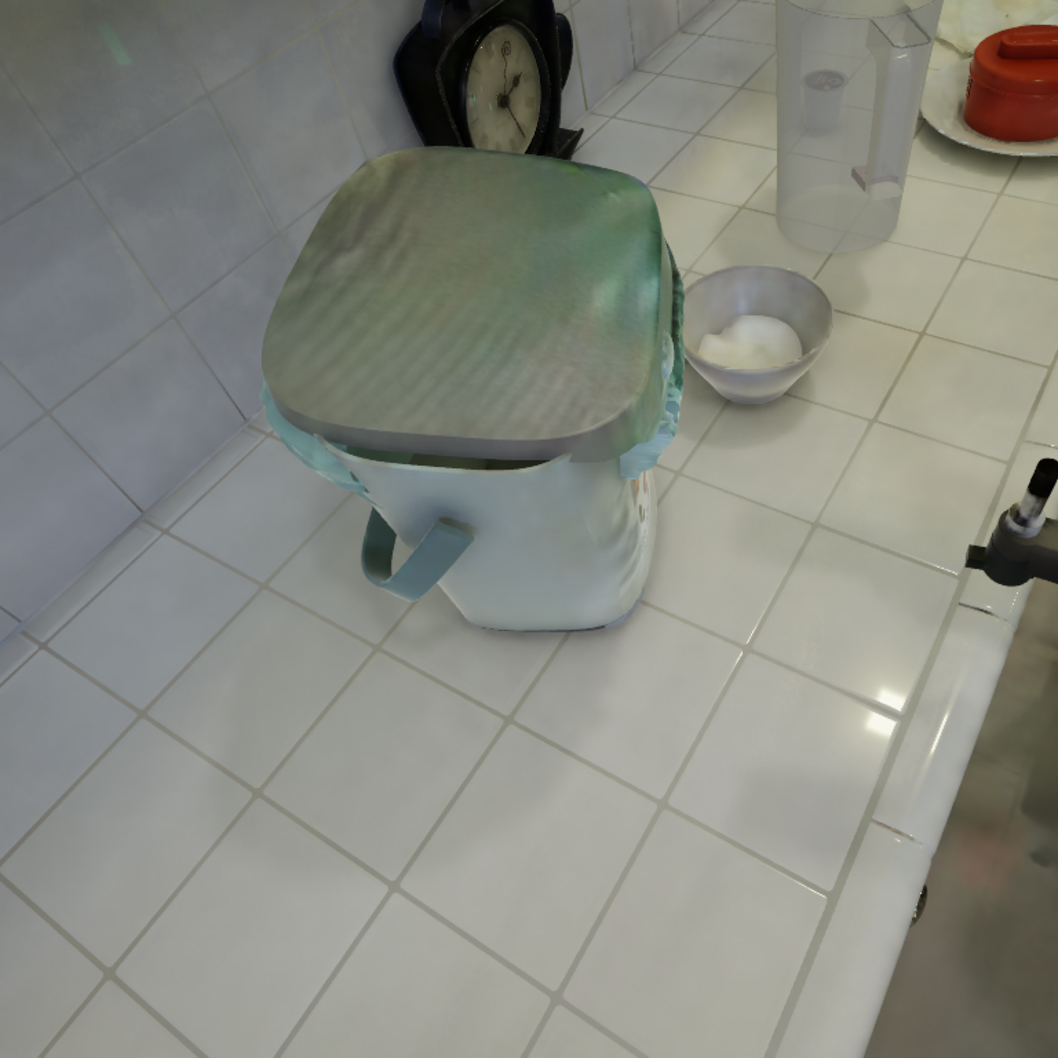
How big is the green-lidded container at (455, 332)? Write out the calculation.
Real span ≈ 19.5 cm
Opposite edges: (261, 356), (679, 416)
Apparent span = √((679 − 261)² + (416 − 356)²) = 422 px
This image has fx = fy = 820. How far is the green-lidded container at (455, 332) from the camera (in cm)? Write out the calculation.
Distance = focal length × real span ÷ apparent span = 820 × 19.5 ÷ 422 = 37.9 cm
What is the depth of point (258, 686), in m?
0.548
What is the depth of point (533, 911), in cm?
44.7
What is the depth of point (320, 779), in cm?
50.4
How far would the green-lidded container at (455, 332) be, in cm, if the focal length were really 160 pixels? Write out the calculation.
Distance = focal length × real span ÷ apparent span = 160 × 19.5 ÷ 422 = 7.4 cm
